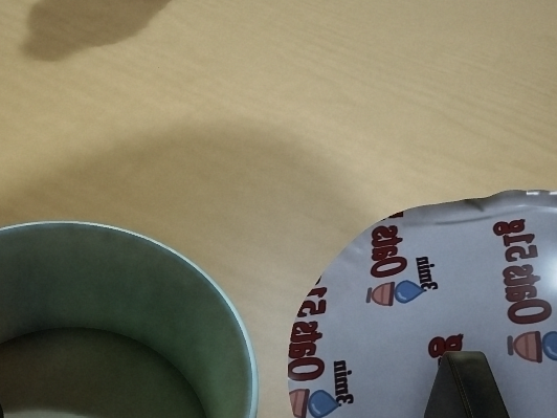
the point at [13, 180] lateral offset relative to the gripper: 9.5 centimetres left
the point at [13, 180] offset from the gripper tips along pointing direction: 16.8 centimetres
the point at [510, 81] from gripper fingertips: 33.2 centimetres
